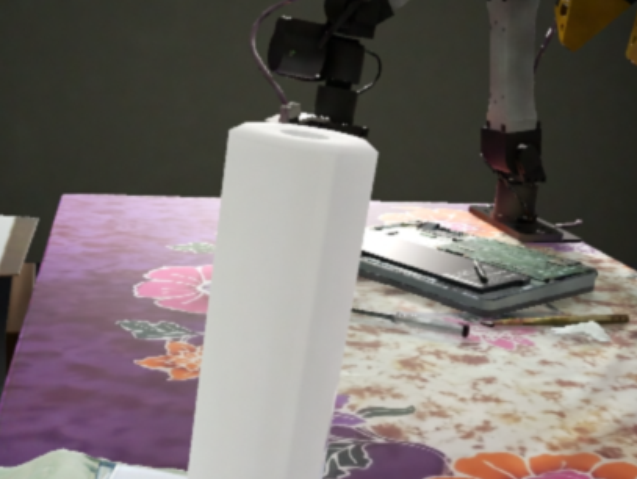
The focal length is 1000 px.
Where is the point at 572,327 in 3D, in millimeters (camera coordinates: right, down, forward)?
(266, 93, 1051)

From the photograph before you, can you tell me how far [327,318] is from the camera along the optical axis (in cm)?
50.7

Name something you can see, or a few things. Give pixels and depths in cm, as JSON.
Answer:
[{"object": "clear screwdriver", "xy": [446, 326], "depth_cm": 100.4}, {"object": "white paper roll", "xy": [282, 373], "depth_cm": 50.4}]

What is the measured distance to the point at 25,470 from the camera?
0.584 metres

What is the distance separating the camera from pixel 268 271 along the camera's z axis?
19.40 inches

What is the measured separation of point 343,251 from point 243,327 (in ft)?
0.209

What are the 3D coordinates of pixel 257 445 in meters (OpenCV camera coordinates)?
(-0.032, 0.107, 0.513)

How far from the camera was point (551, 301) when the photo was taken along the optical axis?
114.7cm

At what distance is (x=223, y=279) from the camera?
50.9cm

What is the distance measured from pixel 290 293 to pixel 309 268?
0.016 meters

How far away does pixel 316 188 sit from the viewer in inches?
19.04

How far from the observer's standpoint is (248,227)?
0.493 metres

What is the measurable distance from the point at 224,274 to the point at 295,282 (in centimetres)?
3.9

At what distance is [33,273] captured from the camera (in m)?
1.311
